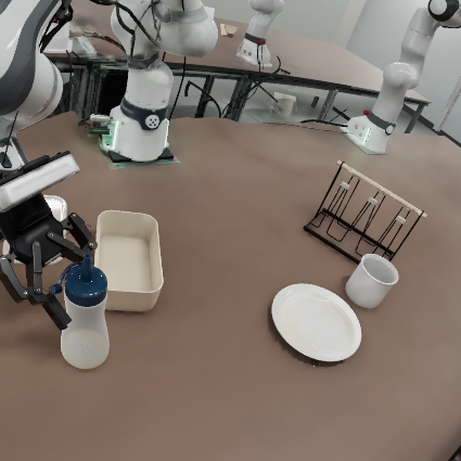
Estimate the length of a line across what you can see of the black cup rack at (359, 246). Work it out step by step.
Real size ≈ 18.7 cm
Opposite edges: (341, 253), (382, 187)
Size in the image = √((382 - 341)² + (253 - 187)²) = 78 px
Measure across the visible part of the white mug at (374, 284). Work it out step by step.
Real size ≈ 8.4 cm
Opposite edges: (355, 269), (386, 293)
Size in the image = √((386 - 355)² + (293 - 269)²) = 39 px
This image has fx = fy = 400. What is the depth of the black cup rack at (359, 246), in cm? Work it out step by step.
Distance from the camera = focal length · real size / size in the image = 400 · 18.7 / 78 = 95.9 cm
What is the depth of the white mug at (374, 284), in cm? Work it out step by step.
Distance from the camera = focal length · real size / size in the image = 400 · 8.4 / 39 = 86.2 cm
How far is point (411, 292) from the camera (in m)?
0.936
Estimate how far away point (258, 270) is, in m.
0.816
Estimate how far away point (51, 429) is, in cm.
41.4
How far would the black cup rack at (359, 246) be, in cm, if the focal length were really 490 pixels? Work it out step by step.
Distance from the camera = focal length · real size / size in the image = 490 · 18.7 / 78 = 117.5 cm
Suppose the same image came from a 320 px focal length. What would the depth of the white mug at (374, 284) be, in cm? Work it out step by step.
Distance from the camera = focal length · real size / size in the image = 320 · 8.4 / 39 = 68.9 cm
